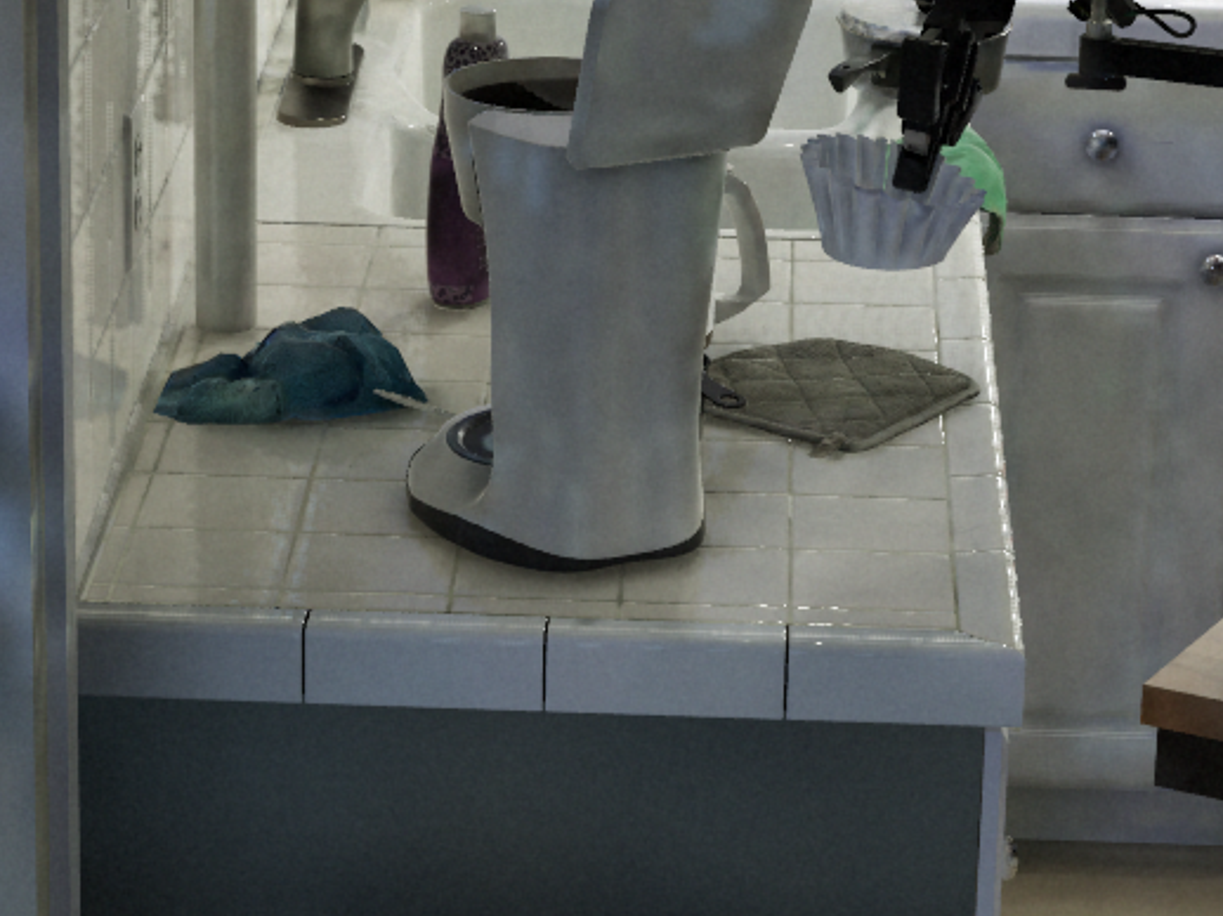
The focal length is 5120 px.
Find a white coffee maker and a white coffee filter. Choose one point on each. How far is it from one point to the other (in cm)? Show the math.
White coffee maker: at (617, 279), depth ≈ 334.5 cm
White coffee filter: at (846, 225), depth ≈ 339.8 cm
Gap across the image ≈ 15.7 cm
Depth gap = 339.8 - 334.5 = 5.3 cm
Distance = √(gap across the image² + depth gap²) = √(15.7² + 5.3²) = 16.6 cm
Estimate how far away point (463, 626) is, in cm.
331.2
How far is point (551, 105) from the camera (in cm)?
350.5
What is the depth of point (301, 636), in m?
3.31
